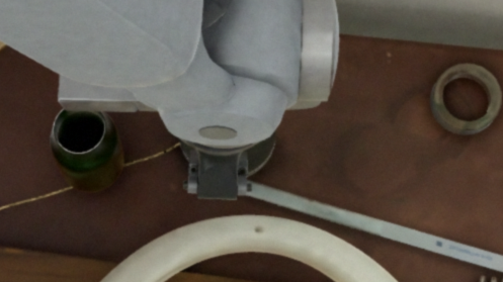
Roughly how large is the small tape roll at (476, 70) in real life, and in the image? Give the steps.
Actual size ≈ 5.1 cm
Edges: (440, 124), (490, 73)
Size in the image = √((490 - 440)² + (124 - 73)²) = 71 px
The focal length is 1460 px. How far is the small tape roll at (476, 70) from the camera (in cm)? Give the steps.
Distance from the camera = focal length · actual size / size in the image = 1460 · 5.1 / 71 = 104.9 cm
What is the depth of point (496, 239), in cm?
102.6
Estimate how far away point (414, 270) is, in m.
1.020
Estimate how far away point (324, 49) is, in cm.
70.4
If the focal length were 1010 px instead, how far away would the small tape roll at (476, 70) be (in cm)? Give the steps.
Distance from the camera = focal length · actual size / size in the image = 1010 · 5.1 / 71 = 72.5 cm
